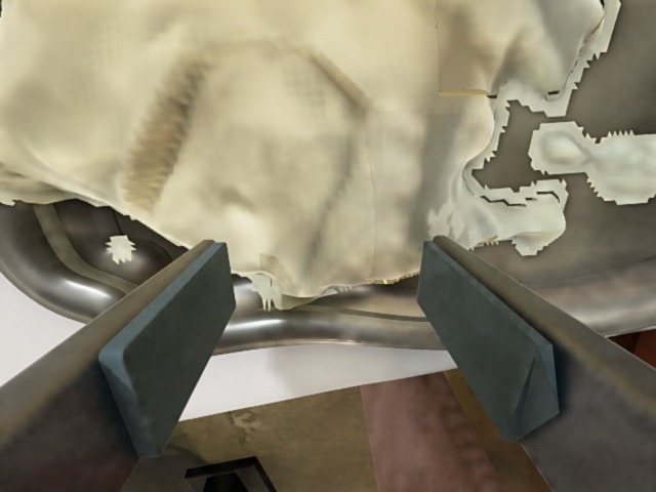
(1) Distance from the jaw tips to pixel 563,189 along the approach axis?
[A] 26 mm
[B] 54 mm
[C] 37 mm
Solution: B
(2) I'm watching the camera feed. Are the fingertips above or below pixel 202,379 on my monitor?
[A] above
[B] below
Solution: A
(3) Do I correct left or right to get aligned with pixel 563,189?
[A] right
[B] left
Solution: A
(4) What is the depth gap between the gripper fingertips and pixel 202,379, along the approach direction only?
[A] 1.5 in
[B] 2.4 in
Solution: B
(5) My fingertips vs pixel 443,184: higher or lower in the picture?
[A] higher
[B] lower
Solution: B
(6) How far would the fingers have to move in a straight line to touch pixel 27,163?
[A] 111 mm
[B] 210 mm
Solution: A
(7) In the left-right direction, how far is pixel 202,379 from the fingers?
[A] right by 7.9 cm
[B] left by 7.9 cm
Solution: B
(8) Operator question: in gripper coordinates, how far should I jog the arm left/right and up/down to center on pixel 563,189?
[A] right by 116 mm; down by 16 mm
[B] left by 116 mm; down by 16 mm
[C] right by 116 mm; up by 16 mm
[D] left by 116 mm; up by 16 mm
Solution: C
